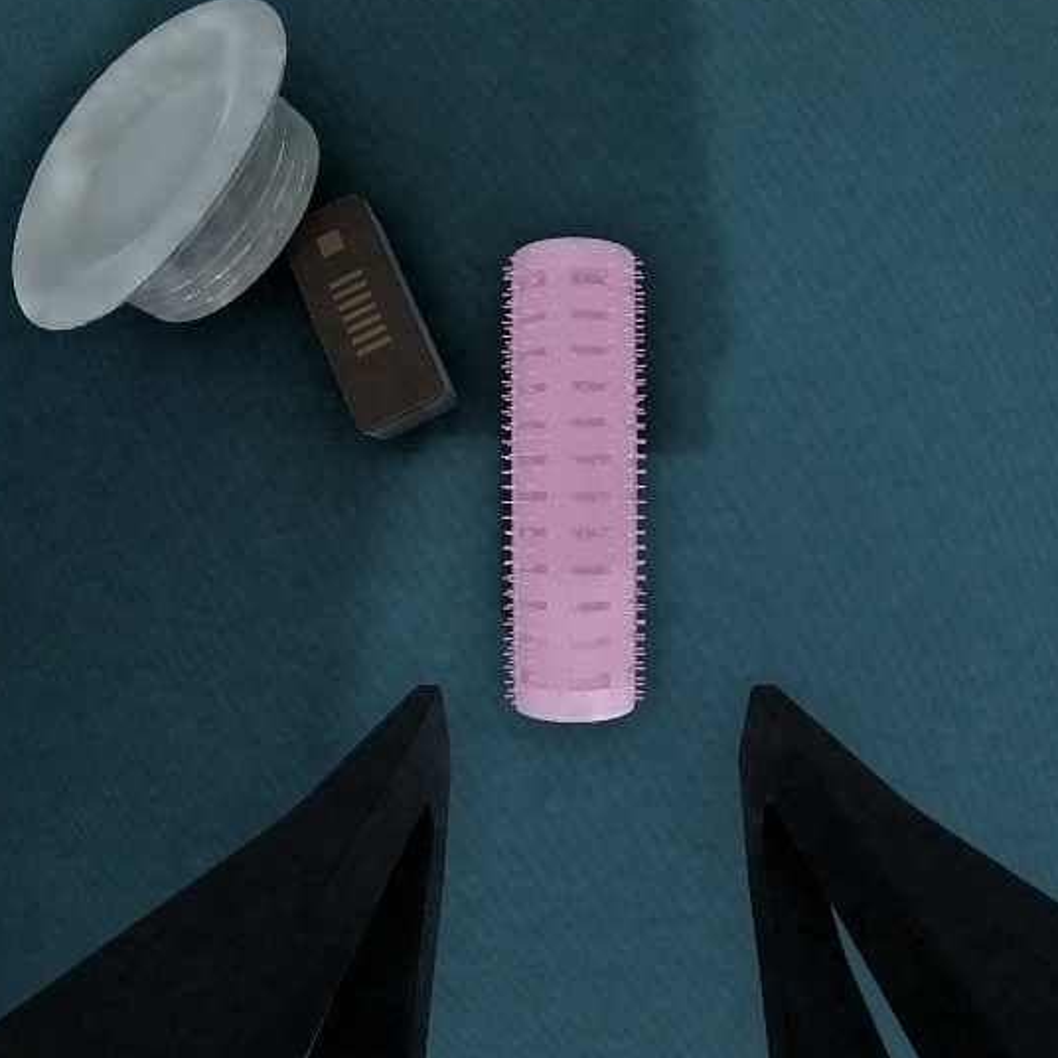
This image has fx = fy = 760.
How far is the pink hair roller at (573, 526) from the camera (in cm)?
11.9
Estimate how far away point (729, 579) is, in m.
0.136
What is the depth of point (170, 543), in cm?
13.5
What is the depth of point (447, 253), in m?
0.128
